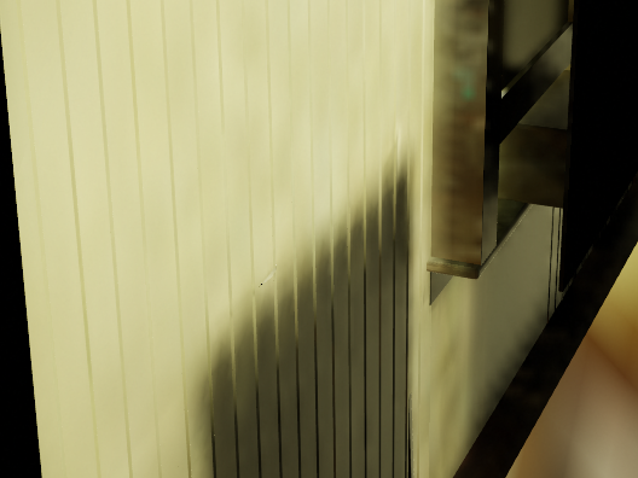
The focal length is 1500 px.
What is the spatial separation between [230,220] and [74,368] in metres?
0.470

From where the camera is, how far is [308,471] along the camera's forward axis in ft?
9.578

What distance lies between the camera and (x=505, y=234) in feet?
11.620

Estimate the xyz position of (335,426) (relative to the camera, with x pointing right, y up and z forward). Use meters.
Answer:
(0.033, -0.374, 3.010)

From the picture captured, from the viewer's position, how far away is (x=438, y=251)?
11.219ft

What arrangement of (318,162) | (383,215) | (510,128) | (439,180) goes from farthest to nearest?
(510,128), (439,180), (383,215), (318,162)

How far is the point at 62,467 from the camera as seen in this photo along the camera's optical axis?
2.044 m

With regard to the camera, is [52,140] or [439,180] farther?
[439,180]

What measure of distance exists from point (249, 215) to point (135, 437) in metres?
0.442

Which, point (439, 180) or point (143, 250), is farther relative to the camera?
point (439, 180)

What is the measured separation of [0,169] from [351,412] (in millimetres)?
1453

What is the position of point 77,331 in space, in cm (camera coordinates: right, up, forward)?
(-32.3, -12.4, 202.4)

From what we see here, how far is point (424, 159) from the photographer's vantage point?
10.769ft

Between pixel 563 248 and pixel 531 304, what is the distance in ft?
3.741

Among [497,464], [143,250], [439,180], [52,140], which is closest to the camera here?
[52,140]

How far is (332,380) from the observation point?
296.4 centimetres

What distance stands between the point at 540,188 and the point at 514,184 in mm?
67

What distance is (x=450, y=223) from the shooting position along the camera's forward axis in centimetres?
337.8

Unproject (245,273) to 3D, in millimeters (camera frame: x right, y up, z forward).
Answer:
(-121, -57, 2500)

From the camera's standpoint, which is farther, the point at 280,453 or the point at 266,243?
the point at 280,453

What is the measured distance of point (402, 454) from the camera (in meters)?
3.471

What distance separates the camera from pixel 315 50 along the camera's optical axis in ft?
8.613

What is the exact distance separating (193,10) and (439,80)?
3.779ft
